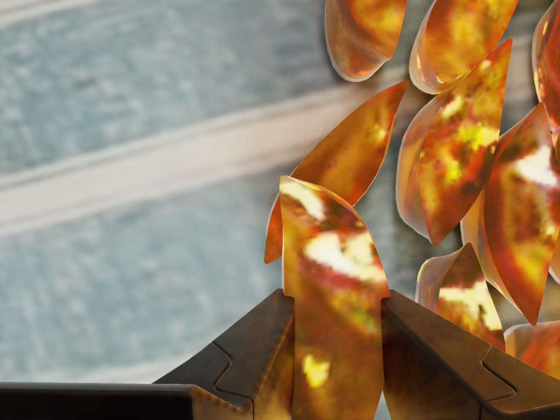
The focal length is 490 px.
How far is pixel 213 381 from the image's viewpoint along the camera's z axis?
63mm

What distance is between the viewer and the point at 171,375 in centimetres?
6.5

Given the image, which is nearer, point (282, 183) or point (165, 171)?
point (282, 183)

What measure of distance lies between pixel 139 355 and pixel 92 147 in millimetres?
75

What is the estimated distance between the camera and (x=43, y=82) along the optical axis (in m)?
0.176

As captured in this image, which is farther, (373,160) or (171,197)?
(171,197)

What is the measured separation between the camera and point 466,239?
157 millimetres

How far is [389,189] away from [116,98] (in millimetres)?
102

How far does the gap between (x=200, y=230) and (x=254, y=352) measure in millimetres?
100

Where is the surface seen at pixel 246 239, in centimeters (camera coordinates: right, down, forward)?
(-1.1, 1.0, 16.8)

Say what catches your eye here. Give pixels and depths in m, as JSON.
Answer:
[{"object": "glossy amber curved shell", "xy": [327, 341], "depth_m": 0.097}]

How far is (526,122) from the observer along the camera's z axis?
0.137 metres

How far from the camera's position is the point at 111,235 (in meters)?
0.171

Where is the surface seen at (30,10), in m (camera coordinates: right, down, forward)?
(-0.091, -0.073, 0.178)

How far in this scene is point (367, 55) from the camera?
0.143 m

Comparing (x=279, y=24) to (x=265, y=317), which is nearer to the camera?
(x=265, y=317)

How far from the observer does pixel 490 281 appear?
0.486ft
